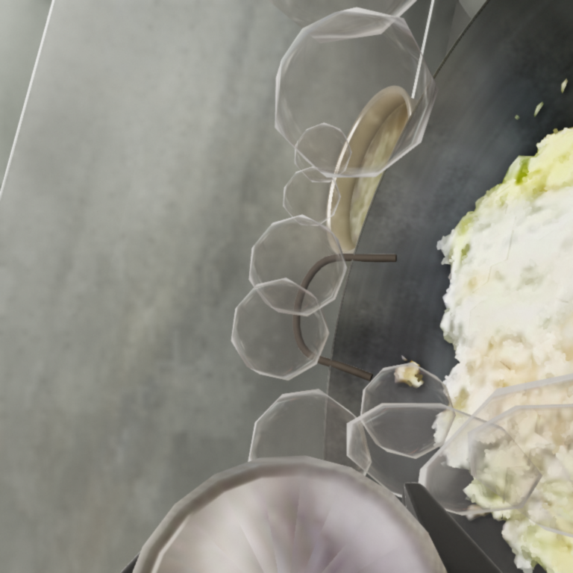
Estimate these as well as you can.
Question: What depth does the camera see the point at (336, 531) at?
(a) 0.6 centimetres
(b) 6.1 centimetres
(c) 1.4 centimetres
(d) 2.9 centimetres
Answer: (b) 6.1 centimetres

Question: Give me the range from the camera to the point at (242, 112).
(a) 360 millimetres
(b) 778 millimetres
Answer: (b) 778 millimetres

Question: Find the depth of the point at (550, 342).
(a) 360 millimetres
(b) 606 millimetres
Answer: (a) 360 millimetres

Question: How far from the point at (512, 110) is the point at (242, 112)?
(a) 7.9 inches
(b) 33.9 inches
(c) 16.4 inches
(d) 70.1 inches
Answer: (c) 16.4 inches

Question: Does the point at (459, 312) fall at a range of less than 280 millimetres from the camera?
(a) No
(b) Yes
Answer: (a) No

